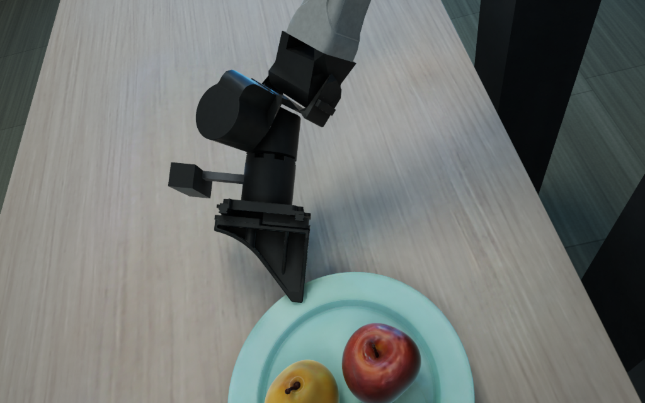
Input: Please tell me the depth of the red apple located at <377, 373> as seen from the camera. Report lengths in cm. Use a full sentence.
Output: The distance from the camera to the red apple located at <377, 373> is 41.3 centimeters.
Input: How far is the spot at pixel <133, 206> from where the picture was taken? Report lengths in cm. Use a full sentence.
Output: The range from the camera to the spot at pixel <133, 206> is 71.7 centimeters.
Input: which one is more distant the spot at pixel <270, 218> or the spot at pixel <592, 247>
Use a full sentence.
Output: When the spot at pixel <270, 218> and the spot at pixel <592, 247> are compared by camera distance, the farther is the spot at pixel <592, 247>.
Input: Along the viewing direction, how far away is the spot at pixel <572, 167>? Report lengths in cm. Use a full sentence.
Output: From the viewpoint of this photo, the spot at pixel <572, 167> is 140.3 centimeters away.
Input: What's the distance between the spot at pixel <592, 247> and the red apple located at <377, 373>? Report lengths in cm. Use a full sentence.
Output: The distance from the spot at pixel <592, 247> to the red apple located at <377, 373> is 106.8 centimeters.
